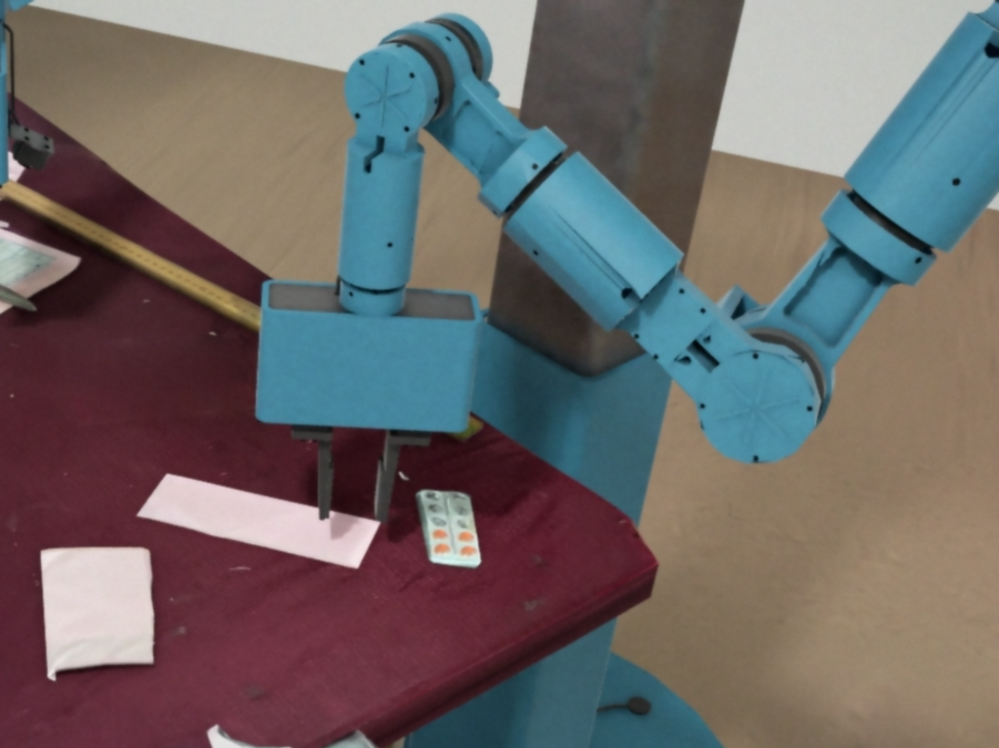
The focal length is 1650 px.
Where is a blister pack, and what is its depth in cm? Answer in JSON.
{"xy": [442, 535], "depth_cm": 119.0}
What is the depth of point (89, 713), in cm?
100.1
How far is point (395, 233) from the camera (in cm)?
102.7
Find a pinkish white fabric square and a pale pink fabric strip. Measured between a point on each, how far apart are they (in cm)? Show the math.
Pinkish white fabric square: at (85, 624), depth: about 105.9 cm
Pale pink fabric strip: at (206, 504), depth: about 119.3 cm
Offset across the image: about 9.2 cm
Depth offset = 119.3 - 105.9 = 13.4 cm
Distance = sqrt(offset across the image^2 + depth offset^2) = sqrt(9.2^2 + 13.4^2) = 16.3 cm
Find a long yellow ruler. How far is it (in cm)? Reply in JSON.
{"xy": [236, 314], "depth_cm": 142.5}
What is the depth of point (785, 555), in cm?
267.8
